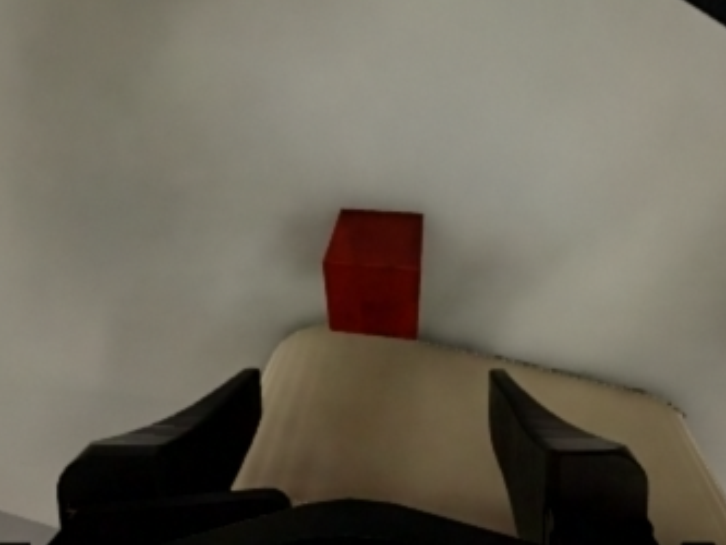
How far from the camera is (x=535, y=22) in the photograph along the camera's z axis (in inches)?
7.41

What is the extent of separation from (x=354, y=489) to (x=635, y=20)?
0.840ft

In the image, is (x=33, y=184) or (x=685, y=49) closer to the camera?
(x=685, y=49)

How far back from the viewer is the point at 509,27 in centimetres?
19.1

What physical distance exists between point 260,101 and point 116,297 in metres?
0.191

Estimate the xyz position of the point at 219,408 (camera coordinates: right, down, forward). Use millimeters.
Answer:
(-44, 38, 163)

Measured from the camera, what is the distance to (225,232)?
297 millimetres

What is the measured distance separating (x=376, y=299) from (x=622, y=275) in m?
0.155

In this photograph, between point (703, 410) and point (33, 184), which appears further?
point (703, 410)

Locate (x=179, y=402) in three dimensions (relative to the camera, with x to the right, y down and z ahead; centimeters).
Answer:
(-14.3, 9.2, 41.9)

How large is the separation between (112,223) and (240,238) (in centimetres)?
8.2

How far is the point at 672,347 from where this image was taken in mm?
309

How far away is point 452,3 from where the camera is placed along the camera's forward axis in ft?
0.618

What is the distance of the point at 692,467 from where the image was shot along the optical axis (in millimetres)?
296

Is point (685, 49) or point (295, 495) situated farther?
point (295, 495)

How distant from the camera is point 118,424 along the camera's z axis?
45.0 cm

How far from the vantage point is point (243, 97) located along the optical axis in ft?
0.772
